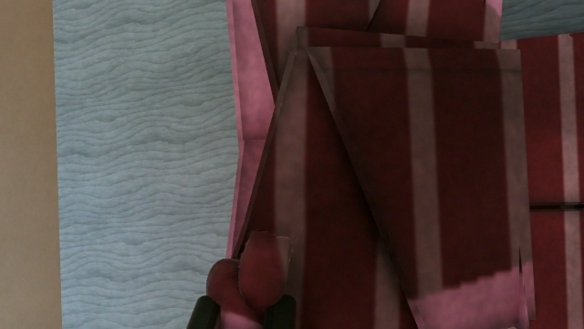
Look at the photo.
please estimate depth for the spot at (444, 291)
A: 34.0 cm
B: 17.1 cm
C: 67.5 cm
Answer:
B
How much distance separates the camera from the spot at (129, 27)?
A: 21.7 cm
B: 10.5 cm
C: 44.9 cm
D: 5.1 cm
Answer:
C
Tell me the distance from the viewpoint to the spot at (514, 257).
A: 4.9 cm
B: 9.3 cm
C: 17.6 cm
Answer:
C
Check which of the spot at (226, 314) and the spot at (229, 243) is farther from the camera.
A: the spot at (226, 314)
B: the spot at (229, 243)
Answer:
B
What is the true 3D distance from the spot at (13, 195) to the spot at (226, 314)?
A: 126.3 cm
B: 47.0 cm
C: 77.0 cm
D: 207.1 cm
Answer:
B
